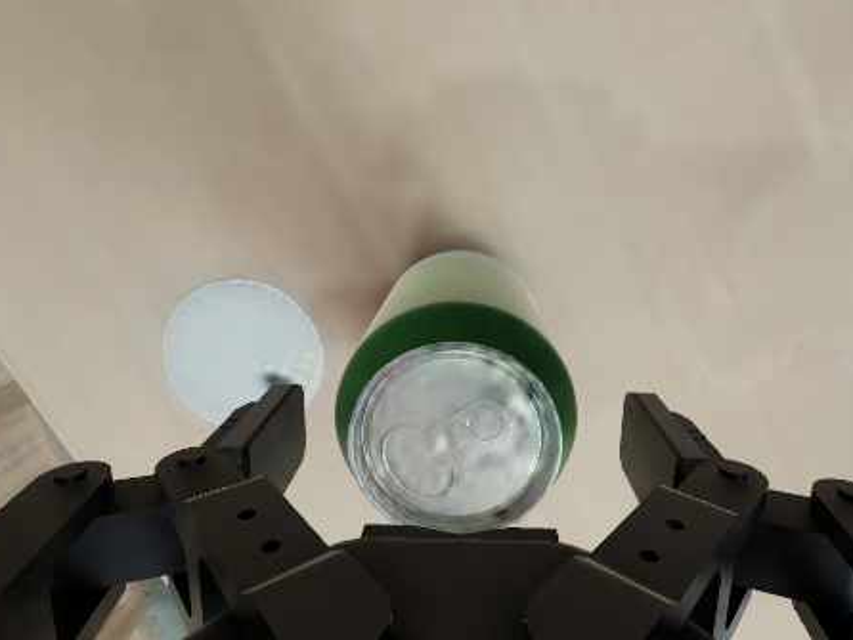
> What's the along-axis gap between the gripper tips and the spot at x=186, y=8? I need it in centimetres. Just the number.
9.2
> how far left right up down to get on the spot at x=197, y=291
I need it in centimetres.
left by 11.6 / up by 1.4
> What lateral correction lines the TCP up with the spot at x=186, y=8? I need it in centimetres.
left by 10.9
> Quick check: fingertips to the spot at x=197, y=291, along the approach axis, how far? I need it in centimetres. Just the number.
9.0
